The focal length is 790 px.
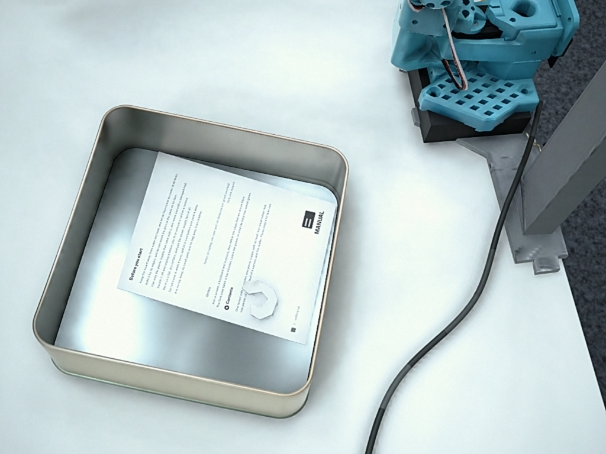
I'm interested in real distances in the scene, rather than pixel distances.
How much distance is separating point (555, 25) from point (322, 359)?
0.28m

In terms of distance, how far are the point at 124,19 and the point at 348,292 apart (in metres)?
0.29

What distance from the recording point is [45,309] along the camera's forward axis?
48.9 cm

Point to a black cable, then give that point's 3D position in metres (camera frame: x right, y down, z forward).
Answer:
(399,379), at (0.064, 0.102, 0.524)

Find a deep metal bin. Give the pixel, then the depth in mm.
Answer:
(141, 342), 525 mm

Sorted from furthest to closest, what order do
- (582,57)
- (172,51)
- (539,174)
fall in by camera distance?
(582,57), (172,51), (539,174)

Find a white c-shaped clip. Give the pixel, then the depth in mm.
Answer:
[268,307], 537 mm

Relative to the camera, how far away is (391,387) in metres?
0.52

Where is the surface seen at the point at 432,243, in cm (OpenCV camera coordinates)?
(9.4, 1.2, 57.5)

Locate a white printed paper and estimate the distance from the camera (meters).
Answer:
[251,227], 0.562 meters

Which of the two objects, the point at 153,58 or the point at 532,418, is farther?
the point at 153,58

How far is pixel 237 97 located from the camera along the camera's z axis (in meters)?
0.61

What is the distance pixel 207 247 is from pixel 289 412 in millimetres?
129

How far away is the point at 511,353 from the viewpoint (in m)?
0.55

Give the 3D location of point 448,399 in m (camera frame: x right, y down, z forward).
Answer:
(0.097, 0.116, 0.529)

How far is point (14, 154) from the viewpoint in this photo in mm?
579

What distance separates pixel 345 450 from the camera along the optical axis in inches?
20.06

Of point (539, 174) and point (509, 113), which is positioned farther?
point (509, 113)

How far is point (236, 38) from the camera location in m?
0.64

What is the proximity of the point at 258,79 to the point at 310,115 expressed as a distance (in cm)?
5.2

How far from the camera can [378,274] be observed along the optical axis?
1.843 feet
